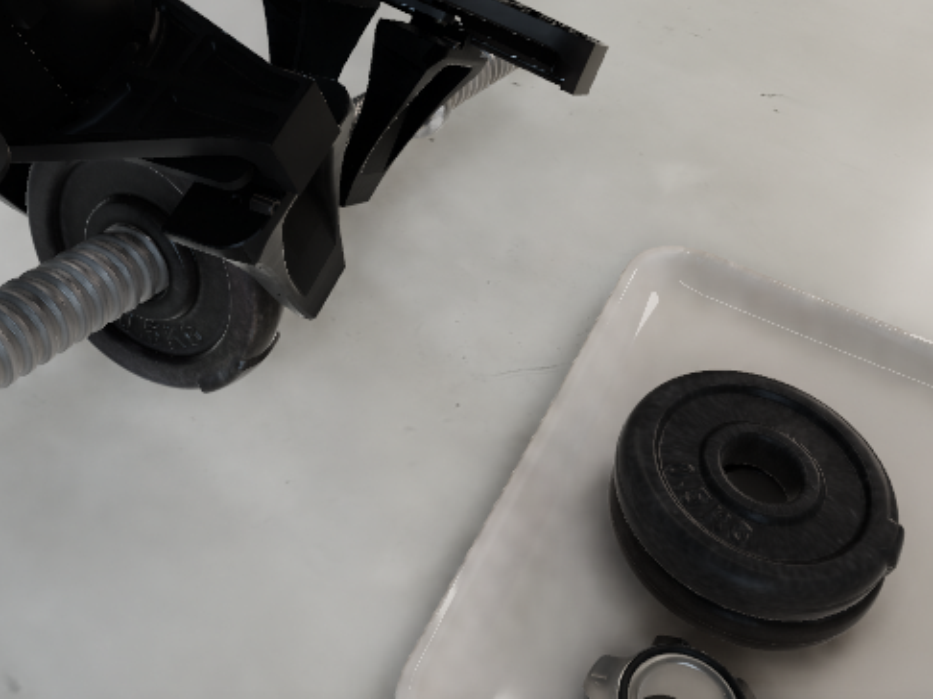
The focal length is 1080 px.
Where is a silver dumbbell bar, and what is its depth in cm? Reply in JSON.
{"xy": [89, 277], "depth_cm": 30.1}
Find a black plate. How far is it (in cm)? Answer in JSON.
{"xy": [701, 519], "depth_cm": 33.3}
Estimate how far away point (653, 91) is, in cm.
59.9
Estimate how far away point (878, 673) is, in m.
0.334
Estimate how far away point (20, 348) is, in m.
0.282
